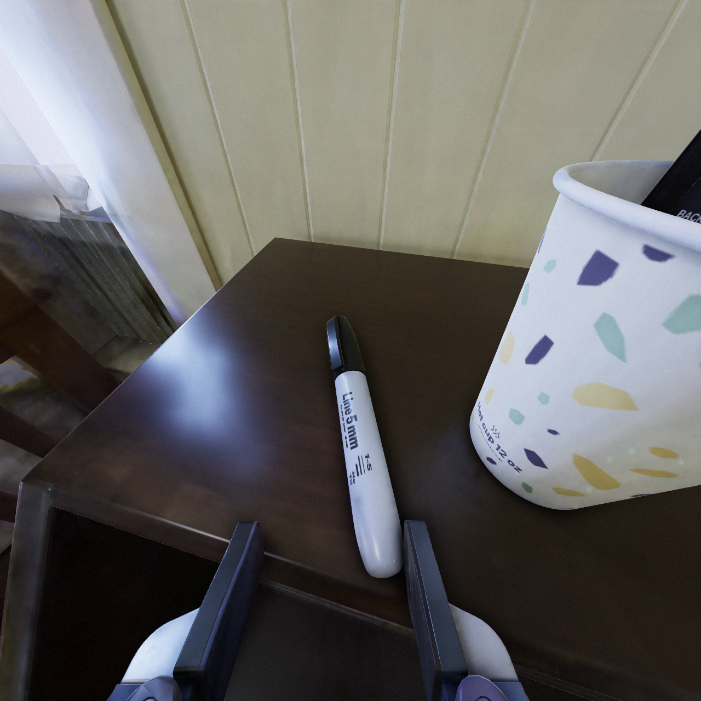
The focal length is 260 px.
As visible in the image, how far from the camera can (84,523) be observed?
0.132 meters

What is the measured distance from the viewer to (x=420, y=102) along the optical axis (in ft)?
0.691

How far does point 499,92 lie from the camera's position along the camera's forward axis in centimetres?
19.7

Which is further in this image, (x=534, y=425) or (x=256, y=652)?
(x=256, y=652)

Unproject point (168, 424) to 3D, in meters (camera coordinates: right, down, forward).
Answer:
(-0.096, 0.039, 0.139)

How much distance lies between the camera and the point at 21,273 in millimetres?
496

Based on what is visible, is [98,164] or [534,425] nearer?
[534,425]

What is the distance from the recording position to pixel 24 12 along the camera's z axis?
0.711 feet

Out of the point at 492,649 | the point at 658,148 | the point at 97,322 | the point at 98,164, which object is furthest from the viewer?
the point at 97,322

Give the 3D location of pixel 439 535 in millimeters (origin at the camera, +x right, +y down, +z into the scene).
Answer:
(36, 75, 106)

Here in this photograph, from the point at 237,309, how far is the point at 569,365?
0.204m

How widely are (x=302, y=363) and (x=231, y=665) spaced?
4.90 inches

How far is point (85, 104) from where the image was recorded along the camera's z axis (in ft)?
0.836

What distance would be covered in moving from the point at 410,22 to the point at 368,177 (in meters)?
0.098

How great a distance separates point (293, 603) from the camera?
0.274 meters

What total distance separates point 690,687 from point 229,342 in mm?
239

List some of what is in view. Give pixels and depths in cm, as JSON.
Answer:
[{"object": "white marker", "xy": [365, 451], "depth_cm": 11.1}]

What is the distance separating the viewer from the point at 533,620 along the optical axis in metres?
0.090
